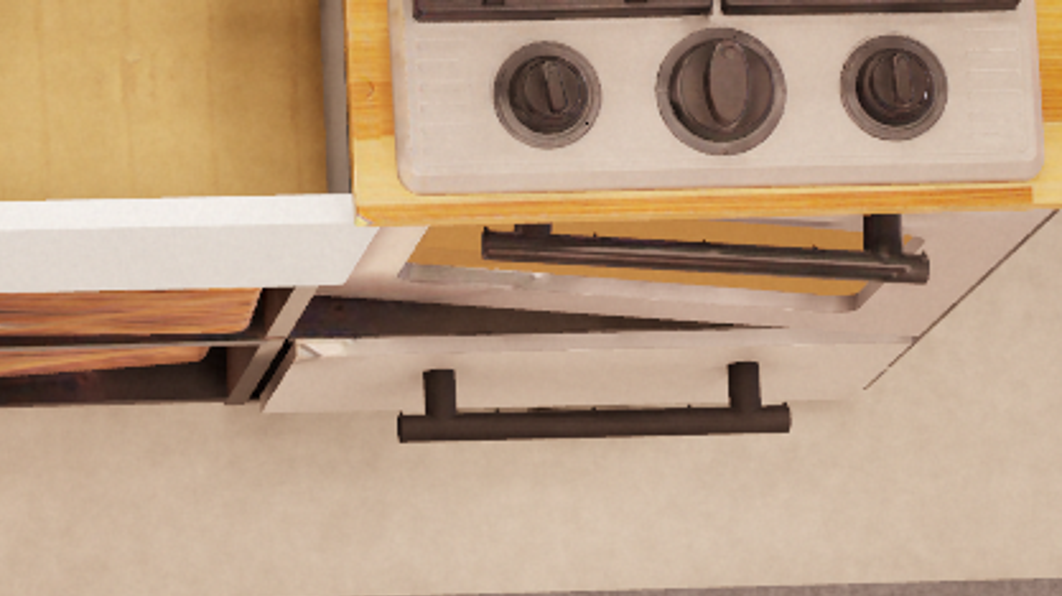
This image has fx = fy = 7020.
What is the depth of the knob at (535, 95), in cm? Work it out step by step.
Physical size ≈ 3.6 cm
Endpoints: (506, 95), (587, 95)
Size in the image = 587 - 506 = 81 px
Distance from the camera = focal length × physical size / size in the image = 7020 × 3.6 / 81 = 312.0 cm
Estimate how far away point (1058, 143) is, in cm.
318.0
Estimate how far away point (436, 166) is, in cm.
314.0
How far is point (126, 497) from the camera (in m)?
3.65
